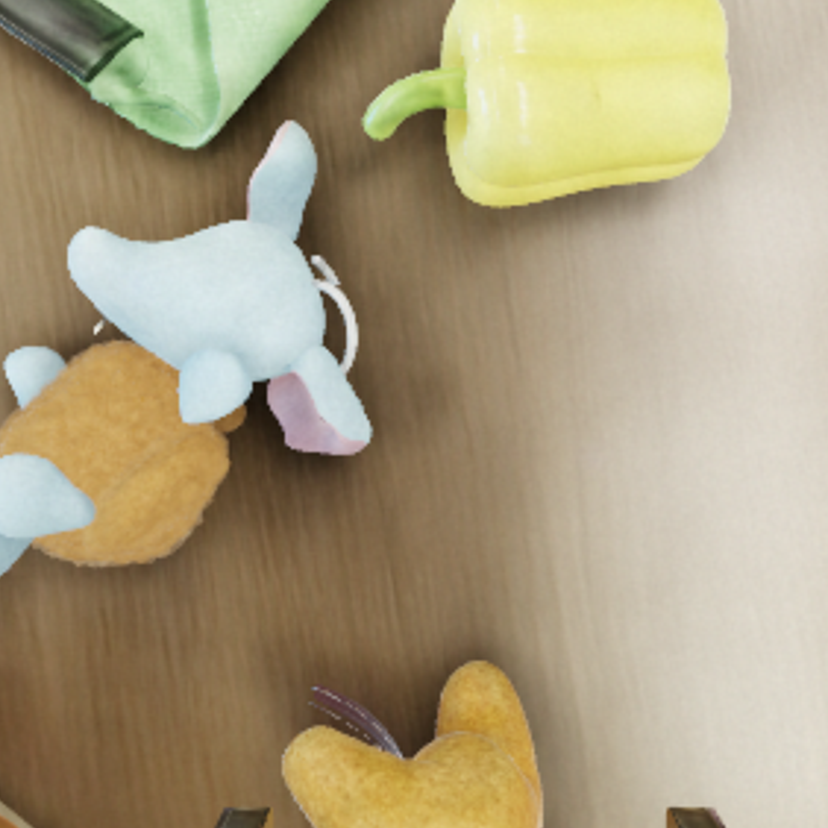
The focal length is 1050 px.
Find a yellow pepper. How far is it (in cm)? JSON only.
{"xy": [632, 107], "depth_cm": 20.5}
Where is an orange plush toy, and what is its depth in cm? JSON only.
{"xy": [424, 820], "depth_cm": 18.9}
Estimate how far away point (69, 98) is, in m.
0.24
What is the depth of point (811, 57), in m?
0.25
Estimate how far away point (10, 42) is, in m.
0.24
